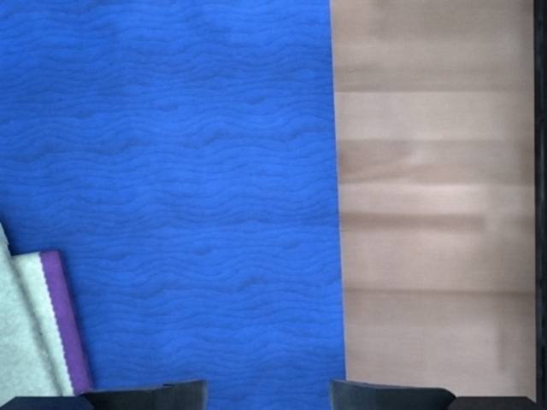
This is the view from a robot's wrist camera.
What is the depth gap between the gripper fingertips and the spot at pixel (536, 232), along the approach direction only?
14.1 centimetres
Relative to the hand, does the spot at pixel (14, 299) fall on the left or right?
Left
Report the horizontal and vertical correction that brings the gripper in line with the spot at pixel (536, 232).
Right 24.1 centimetres, up 7.7 centimetres
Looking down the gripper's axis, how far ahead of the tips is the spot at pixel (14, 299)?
6.9 centimetres
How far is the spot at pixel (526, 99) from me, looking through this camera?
34.4 centimetres
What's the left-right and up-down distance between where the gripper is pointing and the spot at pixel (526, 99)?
Right 23.6 centimetres, up 20.1 centimetres
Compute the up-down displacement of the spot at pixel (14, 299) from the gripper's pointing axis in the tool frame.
Up 3.2 centimetres
